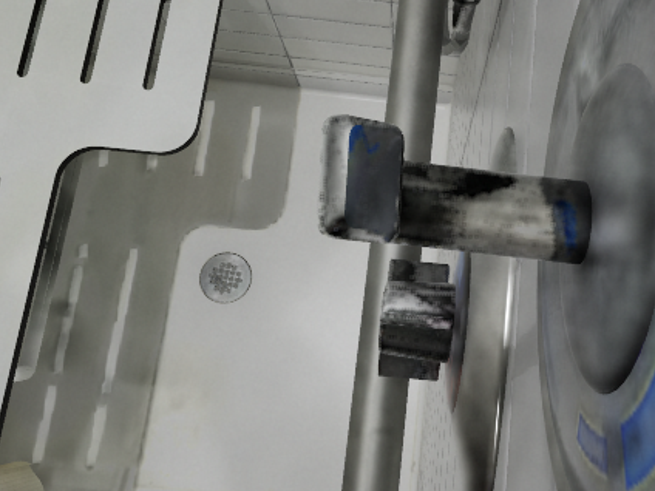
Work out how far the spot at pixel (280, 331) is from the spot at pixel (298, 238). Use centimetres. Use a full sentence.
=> Going straight from the spot at pixel (280, 331) to the spot at pixel (298, 238) covers 21 cm.
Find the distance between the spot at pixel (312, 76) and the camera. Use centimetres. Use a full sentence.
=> The camera sees the spot at pixel (312, 76) at a depth of 133 cm.
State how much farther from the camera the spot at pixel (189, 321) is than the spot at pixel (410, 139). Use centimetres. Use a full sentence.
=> Along the optical axis, the spot at pixel (189, 321) lies beyond the spot at pixel (410, 139) by 90 cm.
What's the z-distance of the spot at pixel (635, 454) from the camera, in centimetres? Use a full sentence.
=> The spot at pixel (635, 454) lies at roughly 6 cm from the camera.
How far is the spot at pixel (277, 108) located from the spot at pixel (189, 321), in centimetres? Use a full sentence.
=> A straight line from the spot at pixel (277, 108) to the spot at pixel (189, 321) would be 53 cm long.
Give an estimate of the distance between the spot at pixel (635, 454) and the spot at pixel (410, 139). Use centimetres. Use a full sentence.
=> Between the spot at pixel (635, 454) and the spot at pixel (410, 139), the distance is 36 cm.
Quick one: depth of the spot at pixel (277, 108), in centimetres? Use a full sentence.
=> From the lens, the spot at pixel (277, 108) is about 139 cm away.
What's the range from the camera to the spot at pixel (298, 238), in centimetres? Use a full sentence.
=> Measured from the camera, the spot at pixel (298, 238) is 132 cm away.
